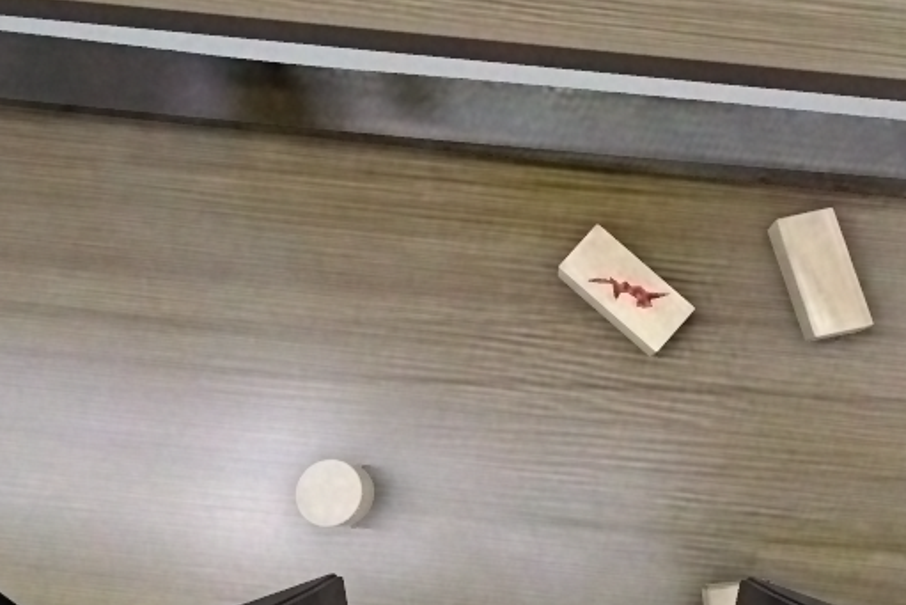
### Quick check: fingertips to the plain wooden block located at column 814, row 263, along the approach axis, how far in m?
0.250 metres

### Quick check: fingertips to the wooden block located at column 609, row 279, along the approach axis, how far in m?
0.242 metres

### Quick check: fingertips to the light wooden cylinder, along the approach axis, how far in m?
0.155 metres

